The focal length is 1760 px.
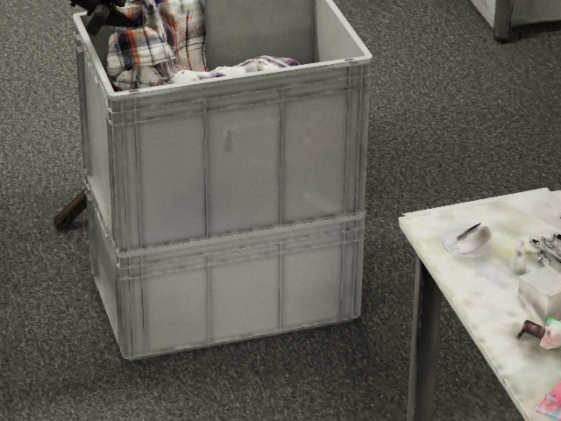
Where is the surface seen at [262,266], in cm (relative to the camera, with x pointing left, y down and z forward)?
(4.2, 13.0, 412.2)

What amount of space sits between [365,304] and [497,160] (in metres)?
0.784

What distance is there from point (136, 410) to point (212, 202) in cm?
50.9

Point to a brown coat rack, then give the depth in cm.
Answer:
(65, 217), 459.2 cm

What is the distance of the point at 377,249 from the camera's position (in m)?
4.555

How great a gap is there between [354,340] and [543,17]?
5.599ft

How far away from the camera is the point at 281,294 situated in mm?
4185

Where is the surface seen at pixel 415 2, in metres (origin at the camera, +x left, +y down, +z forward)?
(-0.437, -0.676, 5.714)

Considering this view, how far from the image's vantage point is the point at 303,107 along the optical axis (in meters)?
3.913

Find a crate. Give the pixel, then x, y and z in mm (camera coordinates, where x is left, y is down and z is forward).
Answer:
(297, 296), at (-41, 206, 4204)

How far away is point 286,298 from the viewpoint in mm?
4197

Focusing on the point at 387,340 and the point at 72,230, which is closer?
the point at 387,340

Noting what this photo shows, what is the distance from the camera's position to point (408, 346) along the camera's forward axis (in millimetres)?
4222

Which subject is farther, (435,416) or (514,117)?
(514,117)

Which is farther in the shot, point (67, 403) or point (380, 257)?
point (380, 257)

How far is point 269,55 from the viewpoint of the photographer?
167.31 inches

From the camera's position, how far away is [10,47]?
543.3 cm

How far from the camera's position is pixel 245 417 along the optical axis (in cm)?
400.1

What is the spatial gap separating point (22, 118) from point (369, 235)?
1137 mm
